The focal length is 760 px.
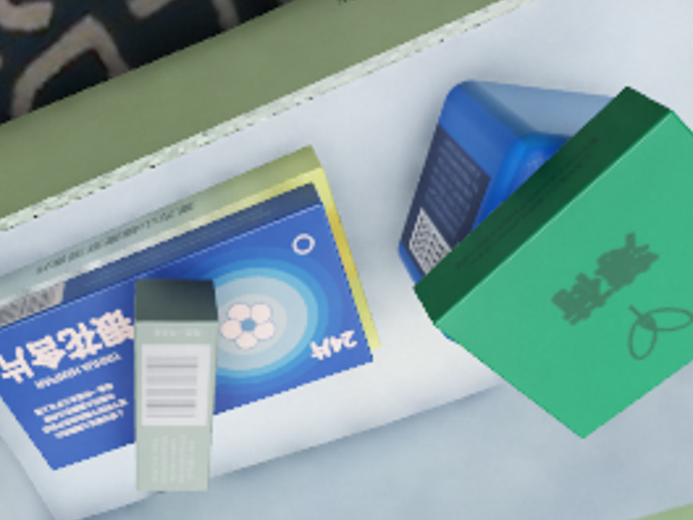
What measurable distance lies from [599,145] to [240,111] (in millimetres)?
79

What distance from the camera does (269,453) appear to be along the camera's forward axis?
0.285 metres

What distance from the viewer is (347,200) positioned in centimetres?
24.4

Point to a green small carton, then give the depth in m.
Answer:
[633,266], 0.186 m

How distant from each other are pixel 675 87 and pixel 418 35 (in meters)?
0.135

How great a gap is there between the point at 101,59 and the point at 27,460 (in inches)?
5.86

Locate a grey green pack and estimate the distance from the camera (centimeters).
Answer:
[187,319], 18.7 centimeters

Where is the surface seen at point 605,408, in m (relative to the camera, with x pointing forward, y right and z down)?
(0.205, 0.061, 0.039)

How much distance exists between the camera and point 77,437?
222 mm

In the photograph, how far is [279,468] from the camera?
280mm

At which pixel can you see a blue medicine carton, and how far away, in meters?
[35,347], 0.204 meters

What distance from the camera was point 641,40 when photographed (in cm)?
24.4

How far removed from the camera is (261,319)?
0.712 feet

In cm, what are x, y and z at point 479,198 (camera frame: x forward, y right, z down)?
(20.2, 2.9, -1.3)

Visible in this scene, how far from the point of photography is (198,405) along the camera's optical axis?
19.8 cm

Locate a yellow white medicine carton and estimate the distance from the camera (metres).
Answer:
(227, 193), 0.223 metres

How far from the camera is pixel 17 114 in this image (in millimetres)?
211
